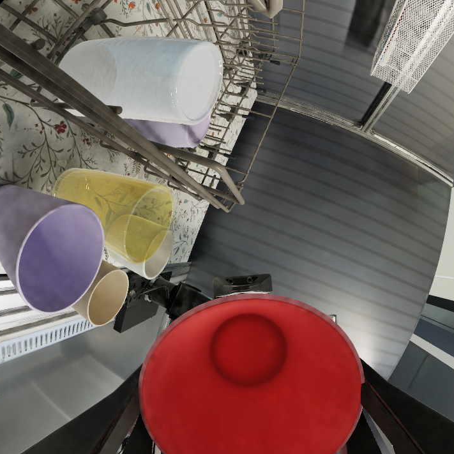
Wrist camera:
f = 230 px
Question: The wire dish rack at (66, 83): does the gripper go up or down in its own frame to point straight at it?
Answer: up

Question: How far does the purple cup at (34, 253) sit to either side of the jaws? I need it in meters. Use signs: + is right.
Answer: -0.209

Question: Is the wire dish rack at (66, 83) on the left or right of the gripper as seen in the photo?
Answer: left

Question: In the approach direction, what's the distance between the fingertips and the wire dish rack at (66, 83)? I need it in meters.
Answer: 0.025

